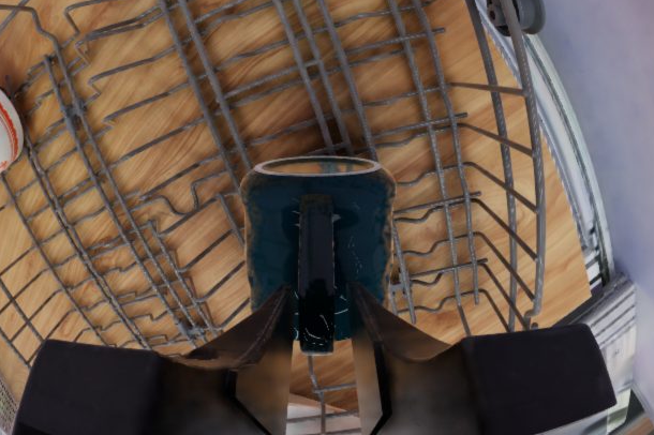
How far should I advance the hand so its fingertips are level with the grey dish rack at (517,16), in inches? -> 2.3in
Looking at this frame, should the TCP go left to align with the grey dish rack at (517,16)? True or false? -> False
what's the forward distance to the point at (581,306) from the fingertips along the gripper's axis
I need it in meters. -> 0.063m
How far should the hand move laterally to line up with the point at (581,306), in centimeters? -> 32.4cm to the right
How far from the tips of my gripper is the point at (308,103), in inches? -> 5.2in
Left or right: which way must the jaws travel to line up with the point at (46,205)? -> Left
